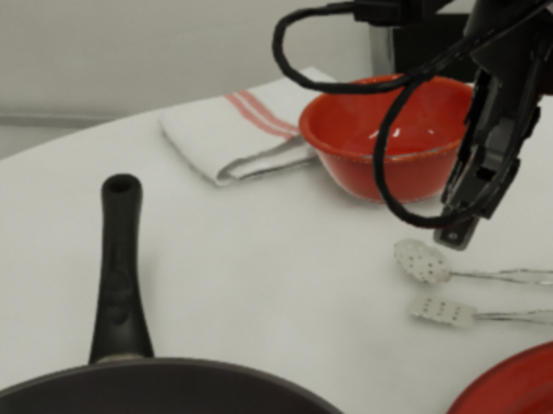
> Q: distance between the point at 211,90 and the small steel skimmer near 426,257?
682 mm.
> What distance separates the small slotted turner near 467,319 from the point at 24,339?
324 mm.
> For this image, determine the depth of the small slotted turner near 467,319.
818 mm.
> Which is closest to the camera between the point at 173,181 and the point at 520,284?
The point at 520,284.
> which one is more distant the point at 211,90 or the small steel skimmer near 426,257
The point at 211,90.
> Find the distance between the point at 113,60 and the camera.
1519 mm.
